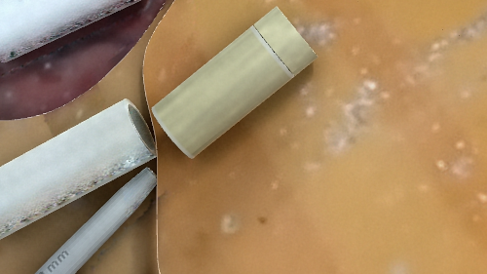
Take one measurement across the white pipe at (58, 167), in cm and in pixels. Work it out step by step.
Real size ≈ 2.5 cm
Opposite edges: (45, 142), (75, 199)
Size in pixels = √((75 − 45)² + (199 − 142)²) = 64 px
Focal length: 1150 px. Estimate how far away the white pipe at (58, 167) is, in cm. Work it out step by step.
Depth = focal length × real size / size in pixels = 1150 × 2.5 / 64 = 44.9 cm
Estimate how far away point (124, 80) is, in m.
0.47
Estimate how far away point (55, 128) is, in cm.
47.5
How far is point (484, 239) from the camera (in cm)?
37.8
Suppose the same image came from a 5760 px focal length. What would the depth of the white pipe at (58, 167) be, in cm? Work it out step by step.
Depth = focal length × real size / size in pixels = 5760 × 2.5 / 64 = 225.0 cm
